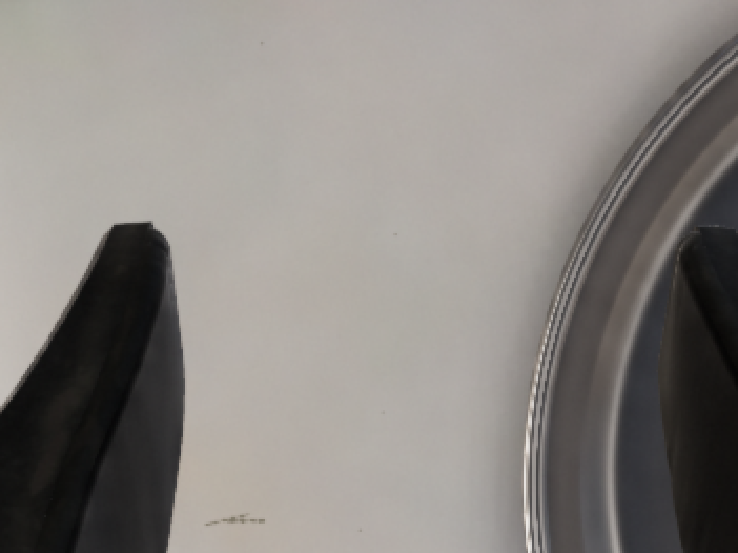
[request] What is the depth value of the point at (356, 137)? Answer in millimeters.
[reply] approximately 334 mm
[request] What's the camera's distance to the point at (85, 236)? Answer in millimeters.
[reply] approximately 338 mm
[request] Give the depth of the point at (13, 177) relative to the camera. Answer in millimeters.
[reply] approximately 340 mm
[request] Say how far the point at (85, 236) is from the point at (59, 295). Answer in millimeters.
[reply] approximately 15 mm
